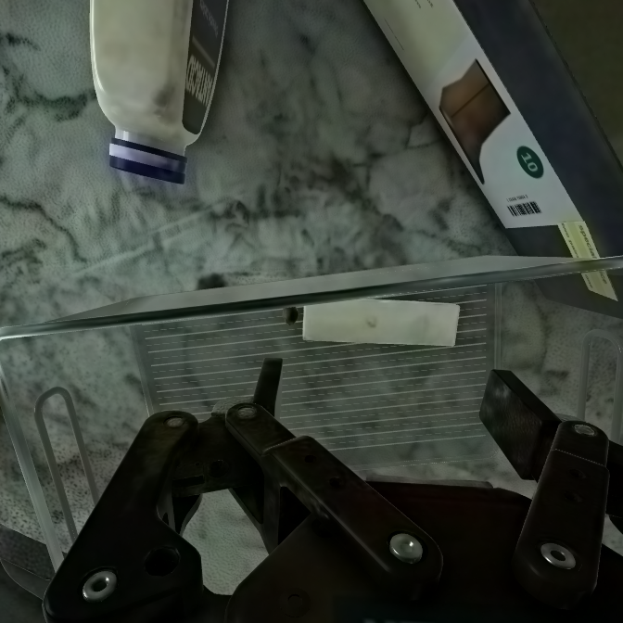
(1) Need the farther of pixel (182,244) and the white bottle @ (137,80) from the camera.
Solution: Pixel (182,244)
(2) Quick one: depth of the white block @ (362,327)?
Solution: About 26.2 cm
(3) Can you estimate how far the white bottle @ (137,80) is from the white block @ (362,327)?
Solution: About 17.0 cm
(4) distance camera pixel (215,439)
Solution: About 10.7 cm
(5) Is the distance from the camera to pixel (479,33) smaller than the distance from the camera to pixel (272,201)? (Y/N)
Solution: Y
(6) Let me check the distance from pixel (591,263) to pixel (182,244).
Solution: About 21.7 cm
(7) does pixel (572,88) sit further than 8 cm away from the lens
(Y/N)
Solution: Y
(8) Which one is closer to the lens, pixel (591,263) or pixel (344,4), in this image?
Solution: Pixel (591,263)
